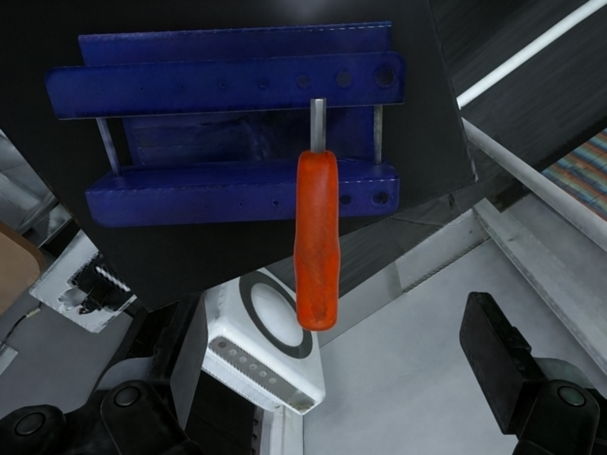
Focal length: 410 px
[request] How far should the end effector advance along its axis to be level with the surface at [408, 201]?
1. 0.053 metres
2. 0.190 metres
3. 0.124 metres
4. 0.081 metres
[reply] 2
[request] Is it a move to the right to line the TCP up with the blue metal bracket near [191, 156]?
1. No
2. Yes
[reply] 1
[request] distance from fingertips to the surface at [330, 15]?
1. 0.031 metres
2. 0.111 metres
3. 0.059 metres
4. 0.208 metres
[reply] 4
[request] which way to nudge the arm for the surface at [408, 201], left or right
1. right
2. left
[reply] 1
[request] How far away from the fingertips is the surface at [392, 2]?
1. 0.217 metres
2. 0.340 metres
[reply] 1
[request] how far do the fingers have to go forward to get to the blue metal bracket near [191, 156]
1. 0.276 metres
2. 0.186 metres
[reply] 2
